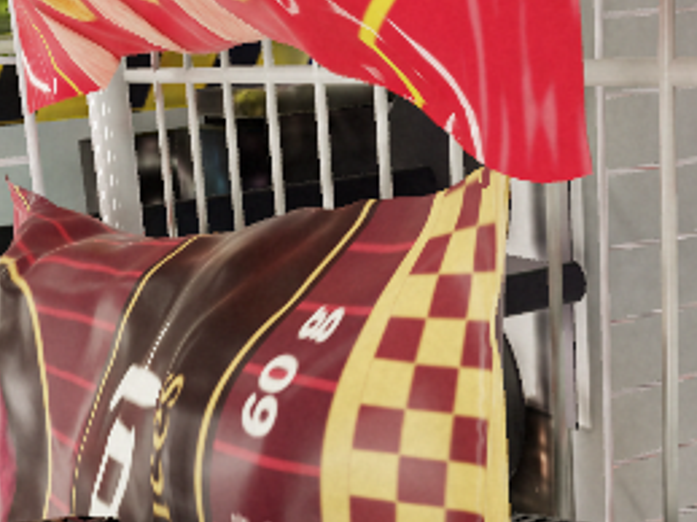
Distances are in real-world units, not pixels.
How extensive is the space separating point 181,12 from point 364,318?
0.06 meters

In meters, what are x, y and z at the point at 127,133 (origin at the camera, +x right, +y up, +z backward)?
(-0.061, 0.035, -0.342)

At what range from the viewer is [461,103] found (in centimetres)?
11.8

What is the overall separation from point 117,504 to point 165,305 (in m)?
0.04

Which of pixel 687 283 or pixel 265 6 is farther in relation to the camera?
pixel 687 283

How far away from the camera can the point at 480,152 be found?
117 mm

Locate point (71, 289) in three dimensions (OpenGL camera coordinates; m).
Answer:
(-0.051, -0.005, -0.227)

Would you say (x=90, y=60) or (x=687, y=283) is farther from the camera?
(x=687, y=283)

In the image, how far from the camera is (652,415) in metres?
1.46

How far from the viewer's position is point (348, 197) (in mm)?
1686

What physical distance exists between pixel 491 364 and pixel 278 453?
0.03m

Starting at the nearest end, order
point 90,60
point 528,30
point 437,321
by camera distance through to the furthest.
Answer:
1. point 528,30
2. point 437,321
3. point 90,60

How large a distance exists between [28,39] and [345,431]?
0.19m

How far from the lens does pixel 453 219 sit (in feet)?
0.47

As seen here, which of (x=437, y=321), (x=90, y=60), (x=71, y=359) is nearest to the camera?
(x=437, y=321)

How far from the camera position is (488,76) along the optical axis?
0.12 m

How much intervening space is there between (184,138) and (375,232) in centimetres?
182.6

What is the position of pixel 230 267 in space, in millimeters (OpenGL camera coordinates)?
(-17, -1, -175)

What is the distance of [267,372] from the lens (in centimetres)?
15.1

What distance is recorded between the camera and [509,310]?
1485 mm

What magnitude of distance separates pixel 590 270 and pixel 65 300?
1343mm

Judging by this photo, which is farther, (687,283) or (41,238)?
(687,283)

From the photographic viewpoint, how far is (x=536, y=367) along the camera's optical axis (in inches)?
65.04
